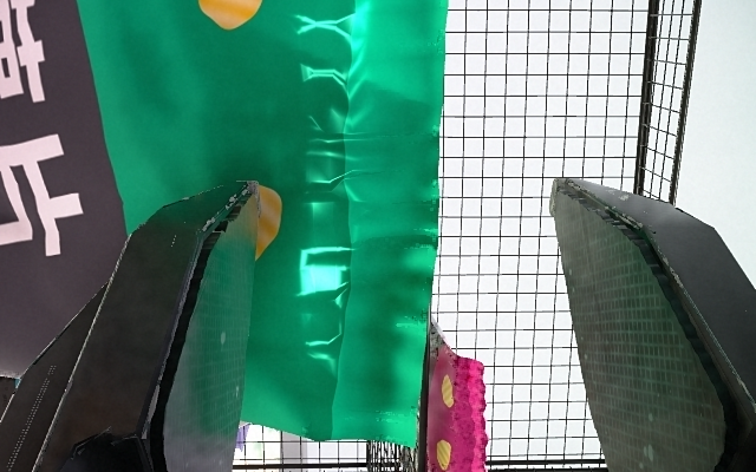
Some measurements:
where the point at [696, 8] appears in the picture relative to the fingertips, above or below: above
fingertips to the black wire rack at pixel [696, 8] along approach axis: 0.270 m
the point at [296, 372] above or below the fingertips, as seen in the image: below
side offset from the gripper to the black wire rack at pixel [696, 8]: 0.163 m right
